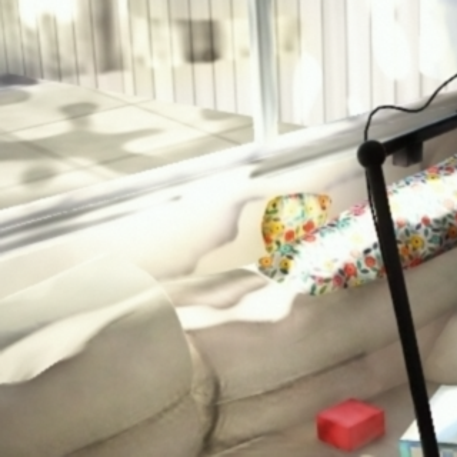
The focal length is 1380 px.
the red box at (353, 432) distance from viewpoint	10 feet
